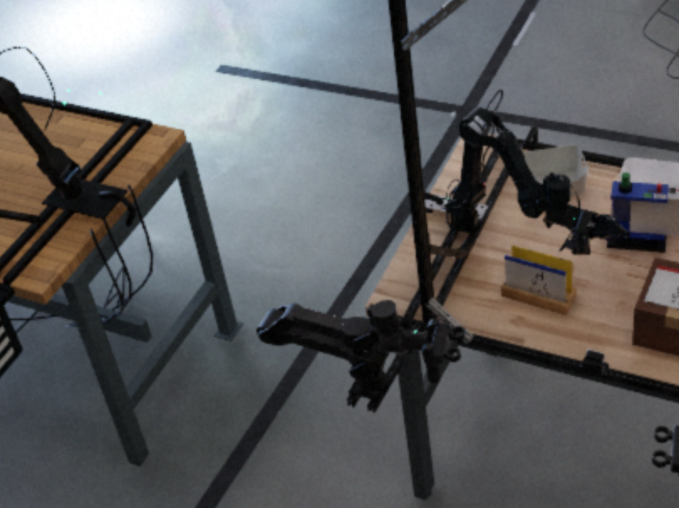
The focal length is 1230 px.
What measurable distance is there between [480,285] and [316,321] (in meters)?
0.54

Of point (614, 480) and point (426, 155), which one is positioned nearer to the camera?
point (614, 480)

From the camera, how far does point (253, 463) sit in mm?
3967

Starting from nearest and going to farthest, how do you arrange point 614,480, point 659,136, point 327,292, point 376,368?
point 376,368 → point 614,480 → point 327,292 → point 659,136

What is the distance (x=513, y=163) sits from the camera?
3021mm

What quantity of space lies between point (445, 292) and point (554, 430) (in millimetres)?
975

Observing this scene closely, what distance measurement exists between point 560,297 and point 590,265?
182mm

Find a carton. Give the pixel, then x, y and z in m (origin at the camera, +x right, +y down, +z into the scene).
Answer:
(659, 321), at (0.751, 0.157, 2.891)

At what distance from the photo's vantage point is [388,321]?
2.74 meters

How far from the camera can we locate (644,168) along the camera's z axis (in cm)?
336.9

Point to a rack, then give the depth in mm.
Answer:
(567, 302), 3066 mm

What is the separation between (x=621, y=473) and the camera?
376.8 centimetres

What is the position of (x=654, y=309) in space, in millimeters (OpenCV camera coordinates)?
(739, 130, 2890)

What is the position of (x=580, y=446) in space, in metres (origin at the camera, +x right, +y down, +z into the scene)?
(0.754, 0.602, 3.859)

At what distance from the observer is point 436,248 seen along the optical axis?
3.00 meters

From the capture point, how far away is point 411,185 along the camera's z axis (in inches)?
109.93

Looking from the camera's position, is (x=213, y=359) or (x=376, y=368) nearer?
(x=376, y=368)

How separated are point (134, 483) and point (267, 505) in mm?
450

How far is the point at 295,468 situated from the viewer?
3.93 meters
